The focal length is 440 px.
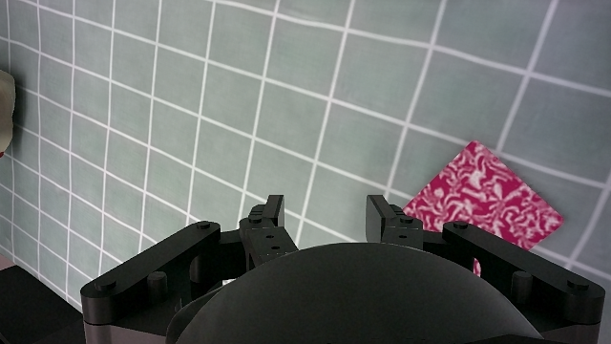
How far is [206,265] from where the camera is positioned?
0.155 meters

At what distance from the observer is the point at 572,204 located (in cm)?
20.4

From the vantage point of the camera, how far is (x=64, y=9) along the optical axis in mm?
359

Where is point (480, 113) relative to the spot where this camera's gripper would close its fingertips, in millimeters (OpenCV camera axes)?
(76, -50, 11)

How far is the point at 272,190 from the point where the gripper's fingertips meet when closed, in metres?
0.091

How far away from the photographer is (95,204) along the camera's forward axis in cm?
39.1

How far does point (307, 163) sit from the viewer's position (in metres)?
0.271

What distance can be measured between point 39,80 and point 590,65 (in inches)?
16.49

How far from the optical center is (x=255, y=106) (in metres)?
0.283

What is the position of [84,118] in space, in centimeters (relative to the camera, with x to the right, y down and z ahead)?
(-18.9, -4.6, 37.6)

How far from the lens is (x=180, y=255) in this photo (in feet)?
0.441

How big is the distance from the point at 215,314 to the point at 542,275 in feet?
0.309

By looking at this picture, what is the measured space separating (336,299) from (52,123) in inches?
16.56

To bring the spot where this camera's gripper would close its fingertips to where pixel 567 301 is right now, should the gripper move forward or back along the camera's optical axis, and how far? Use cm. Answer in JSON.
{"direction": "back", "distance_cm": 9.4}

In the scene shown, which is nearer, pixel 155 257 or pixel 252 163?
pixel 155 257

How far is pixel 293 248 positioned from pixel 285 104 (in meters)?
0.159

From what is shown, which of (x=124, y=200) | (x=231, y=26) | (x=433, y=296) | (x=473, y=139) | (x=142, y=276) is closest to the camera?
(x=433, y=296)

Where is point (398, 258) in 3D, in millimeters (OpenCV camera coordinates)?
(15, 14, 69)

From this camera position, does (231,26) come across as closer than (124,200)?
Yes

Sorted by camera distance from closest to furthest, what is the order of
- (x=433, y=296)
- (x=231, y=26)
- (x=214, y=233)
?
(x=433, y=296)
(x=214, y=233)
(x=231, y=26)

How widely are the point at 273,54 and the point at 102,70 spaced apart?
0.165 meters

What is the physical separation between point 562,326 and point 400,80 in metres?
0.151

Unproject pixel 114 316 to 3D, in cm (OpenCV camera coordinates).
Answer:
(-4.8, 3.6, 11.0)

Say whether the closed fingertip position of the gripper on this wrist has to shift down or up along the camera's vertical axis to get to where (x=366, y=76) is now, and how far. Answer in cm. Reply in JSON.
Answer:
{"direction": "up", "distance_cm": 7.4}

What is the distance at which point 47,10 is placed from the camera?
14.58 inches

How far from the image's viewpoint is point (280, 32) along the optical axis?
26.3 centimetres
